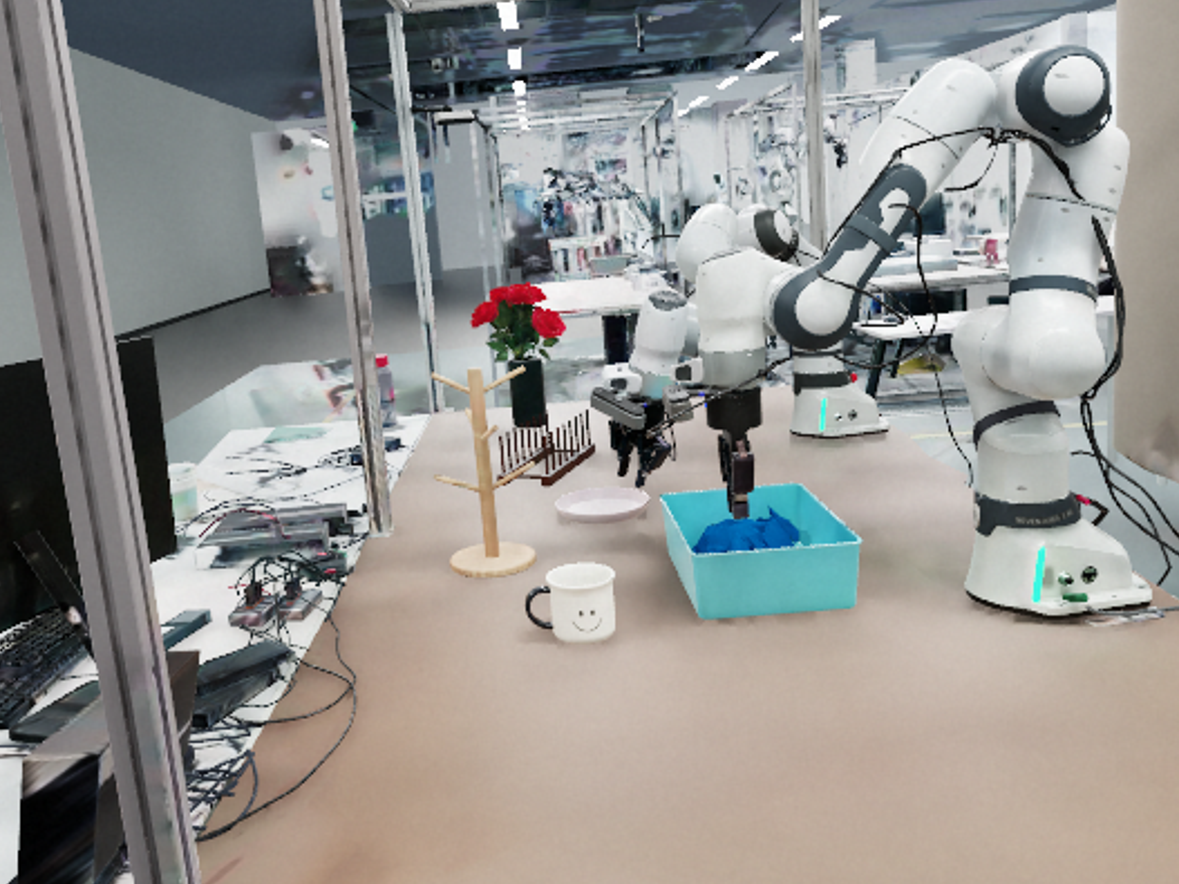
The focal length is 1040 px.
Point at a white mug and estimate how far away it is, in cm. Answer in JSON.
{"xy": [573, 594], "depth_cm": 140.4}
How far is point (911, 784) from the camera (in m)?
1.027
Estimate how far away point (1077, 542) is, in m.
1.359
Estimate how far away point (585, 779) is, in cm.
108.8
